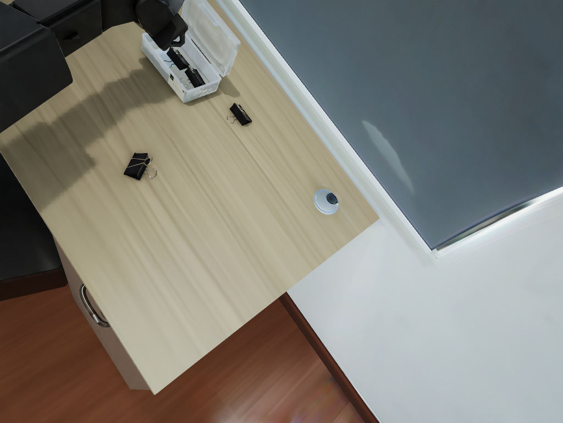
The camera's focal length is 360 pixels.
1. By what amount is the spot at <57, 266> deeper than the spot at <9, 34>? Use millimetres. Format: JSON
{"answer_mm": 573}
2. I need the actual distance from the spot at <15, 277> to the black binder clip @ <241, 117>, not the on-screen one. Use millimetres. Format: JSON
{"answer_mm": 731}
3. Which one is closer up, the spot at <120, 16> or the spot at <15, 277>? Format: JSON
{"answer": "spot at <120, 16>"}
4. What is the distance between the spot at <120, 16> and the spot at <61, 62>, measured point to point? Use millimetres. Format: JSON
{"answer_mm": 153}
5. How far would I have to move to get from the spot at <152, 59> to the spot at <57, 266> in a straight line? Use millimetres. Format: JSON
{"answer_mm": 624}
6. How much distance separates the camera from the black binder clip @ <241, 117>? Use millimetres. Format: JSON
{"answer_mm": 814}
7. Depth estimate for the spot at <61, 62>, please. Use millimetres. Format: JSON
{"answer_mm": 474}
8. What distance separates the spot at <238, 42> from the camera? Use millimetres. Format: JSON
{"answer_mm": 724}
